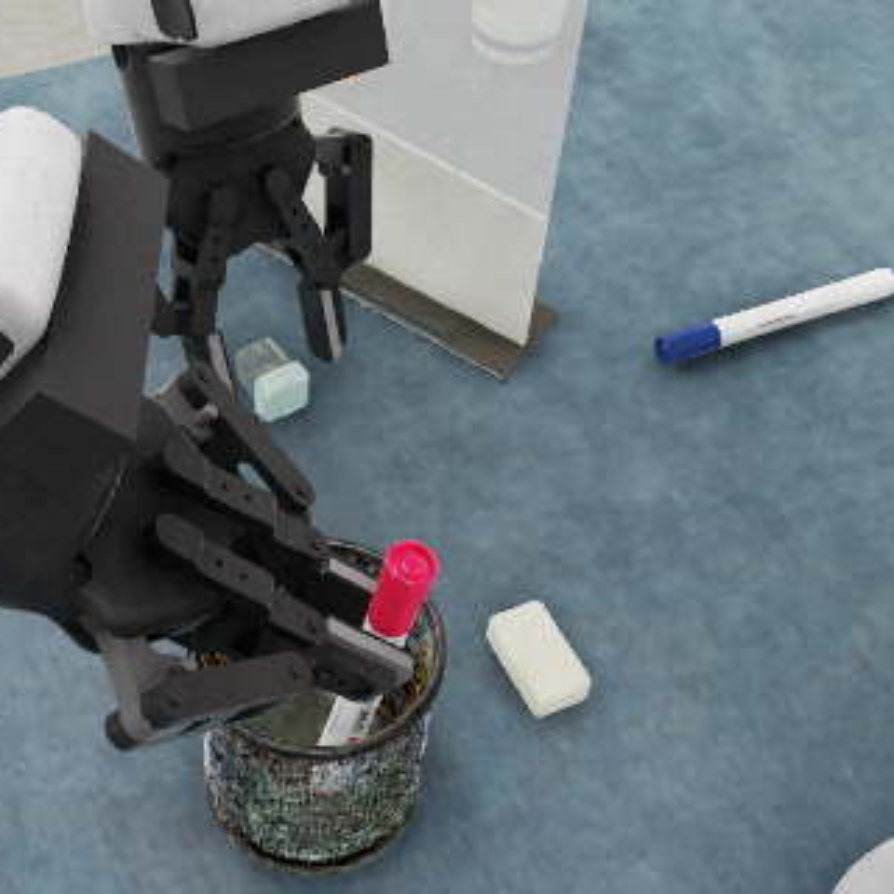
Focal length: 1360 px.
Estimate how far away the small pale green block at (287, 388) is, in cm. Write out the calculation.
Real size ≈ 2.8 cm
Edges: (254, 405), (307, 379)
Size in the image = √((307 − 254)² + (405 − 379)²) = 59 px
Depth = focal length × real size ÷ size in the image = 1360 × 2.8 ÷ 59 = 64.5 cm
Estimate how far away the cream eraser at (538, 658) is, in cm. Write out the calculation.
Real size ≈ 4.6 cm
Edges: (508, 610), (568, 706)
Size in the image = √((568 − 508)² + (706 − 610)²) = 113 px
Depth = focal length × real size ÷ size in the image = 1360 × 4.6 ÷ 113 = 55.4 cm
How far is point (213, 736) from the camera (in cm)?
47.4
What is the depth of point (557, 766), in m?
0.547
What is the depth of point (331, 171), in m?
0.627
